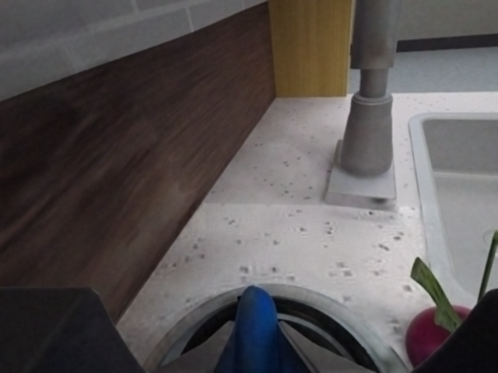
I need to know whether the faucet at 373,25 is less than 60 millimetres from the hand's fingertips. nope
